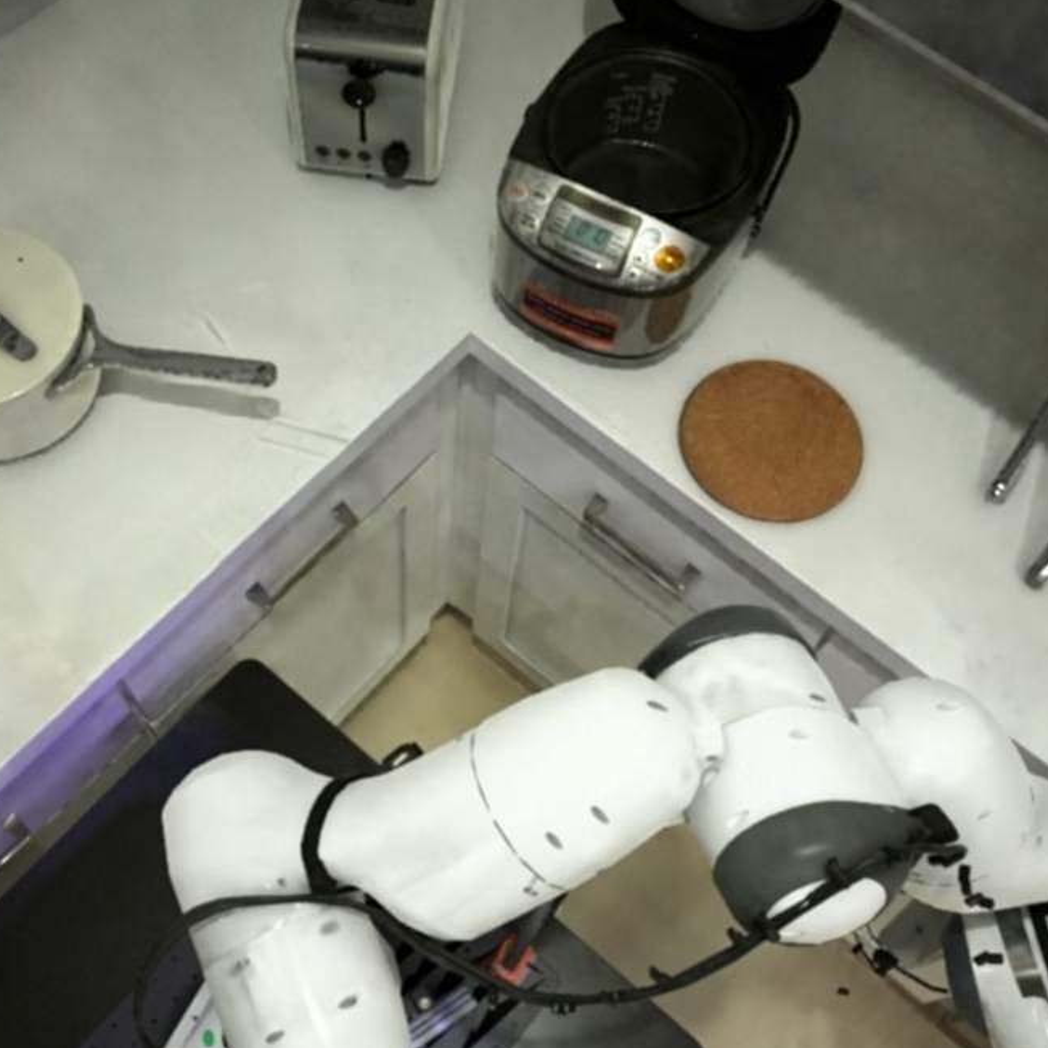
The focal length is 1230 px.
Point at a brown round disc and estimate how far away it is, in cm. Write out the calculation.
Position in the image: (772, 452)
Endpoints: (678, 442), (863, 442)
Apparent size = 863 - 678 = 185 px
True size ≈ 18.7 cm
Depth = focal length · true size / apparent size = 1230 · 18.7 / 185 = 124.3 cm
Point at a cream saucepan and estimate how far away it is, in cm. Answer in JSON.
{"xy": [60, 393], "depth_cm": 112.5}
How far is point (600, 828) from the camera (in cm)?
67.1
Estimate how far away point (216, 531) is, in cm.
116.4
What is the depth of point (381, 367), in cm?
124.7
